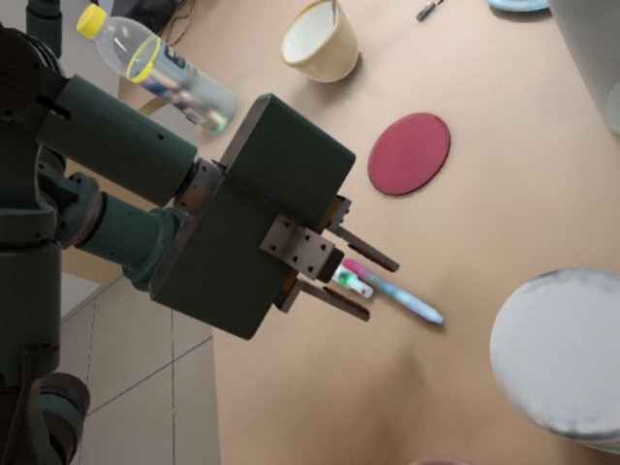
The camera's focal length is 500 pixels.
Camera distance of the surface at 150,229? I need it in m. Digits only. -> 0.831
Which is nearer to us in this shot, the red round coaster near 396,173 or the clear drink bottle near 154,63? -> red round coaster
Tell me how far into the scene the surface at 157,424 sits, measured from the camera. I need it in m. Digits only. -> 1.796
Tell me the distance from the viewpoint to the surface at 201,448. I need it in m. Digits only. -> 1.607
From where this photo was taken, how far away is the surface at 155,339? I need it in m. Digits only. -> 2.012
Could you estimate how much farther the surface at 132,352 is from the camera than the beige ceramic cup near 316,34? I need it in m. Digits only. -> 1.455
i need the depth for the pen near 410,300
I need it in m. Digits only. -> 0.428
